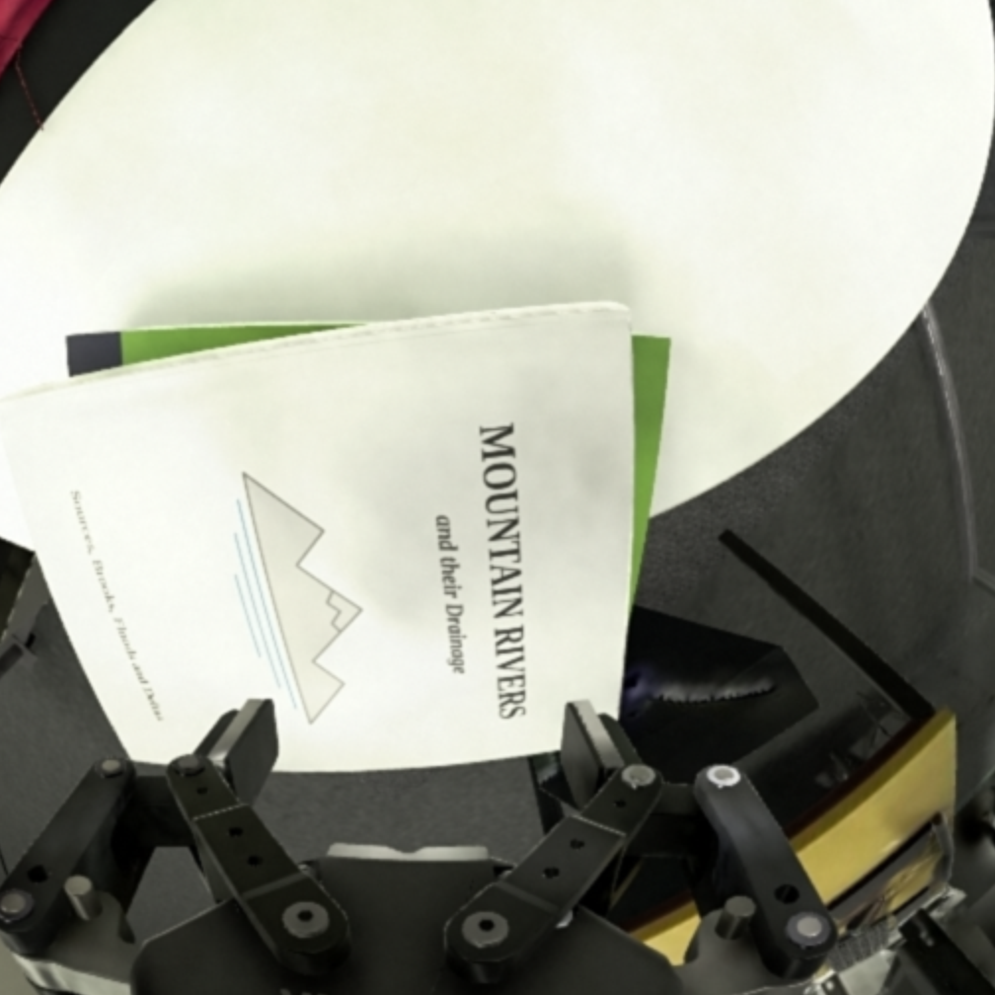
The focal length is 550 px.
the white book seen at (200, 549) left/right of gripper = left
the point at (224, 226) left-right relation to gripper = left
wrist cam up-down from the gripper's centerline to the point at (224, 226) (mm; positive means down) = -182
